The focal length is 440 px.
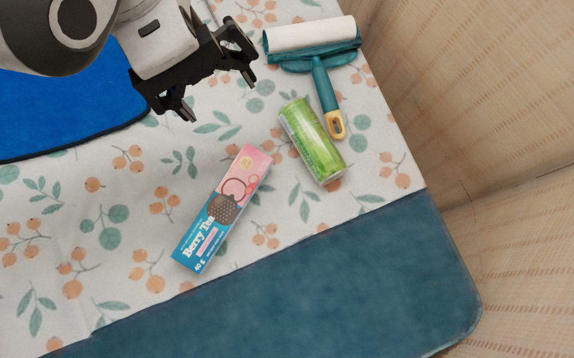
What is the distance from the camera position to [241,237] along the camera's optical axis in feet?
2.319

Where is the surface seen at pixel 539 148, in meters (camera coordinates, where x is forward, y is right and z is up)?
(0.843, 0.480, 0.059)

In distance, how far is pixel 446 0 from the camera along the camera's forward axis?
827 millimetres

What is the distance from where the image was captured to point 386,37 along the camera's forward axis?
1.026 metres

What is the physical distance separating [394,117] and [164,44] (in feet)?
2.929

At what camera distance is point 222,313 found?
26.58 inches

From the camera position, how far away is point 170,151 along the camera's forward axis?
730mm

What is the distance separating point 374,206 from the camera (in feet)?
2.438

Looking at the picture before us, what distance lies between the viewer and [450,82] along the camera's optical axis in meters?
0.945

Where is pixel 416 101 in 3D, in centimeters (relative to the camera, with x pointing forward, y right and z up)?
(107.9, 31.4, 18.9)

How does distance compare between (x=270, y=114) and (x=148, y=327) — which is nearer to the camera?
(x=148, y=327)

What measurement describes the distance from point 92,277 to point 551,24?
31.61 inches

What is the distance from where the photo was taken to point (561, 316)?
1.852 ft

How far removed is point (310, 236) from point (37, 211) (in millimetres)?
426

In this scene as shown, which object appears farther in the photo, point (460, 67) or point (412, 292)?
point (460, 67)

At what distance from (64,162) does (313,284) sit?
0.440m

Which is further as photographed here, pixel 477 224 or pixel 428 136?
pixel 428 136

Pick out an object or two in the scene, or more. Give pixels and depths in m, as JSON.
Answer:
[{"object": "lint roller", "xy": [291, 48], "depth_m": 0.772}, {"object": "green can", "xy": [310, 138], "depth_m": 0.706}]
